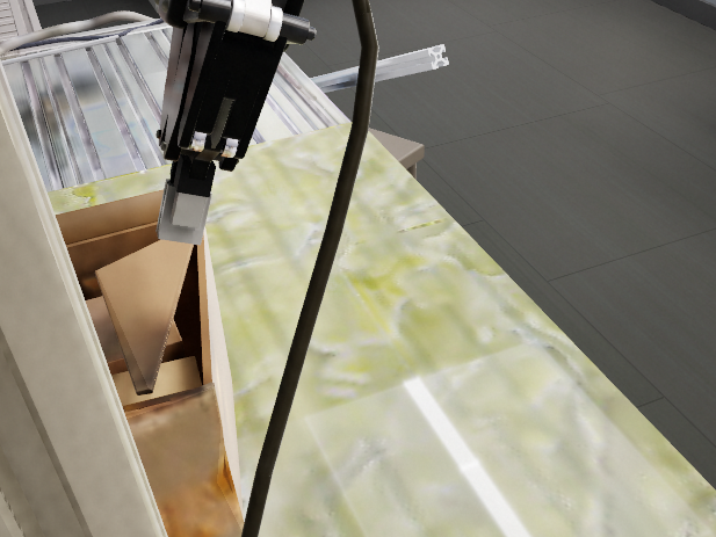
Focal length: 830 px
1. Tell me how far into the scene the point at [672, 319] sits, measured from the camera.
About 1.743 m from the camera.
2. Which has more distance from the camera: the point at [287, 536] or the point at [601, 202]?
The point at [601, 202] is further away.
3. Next: depth of the point at [694, 204] minus depth of the point at [252, 67].
Estimated 1.790 m.
4. which is nearer, the point at [422, 391] or the point at [310, 512]
Closer: the point at [310, 512]
5. Checking: how far is the point at [252, 67] from the point at [310, 512]?
Best guess: 0.287 m.
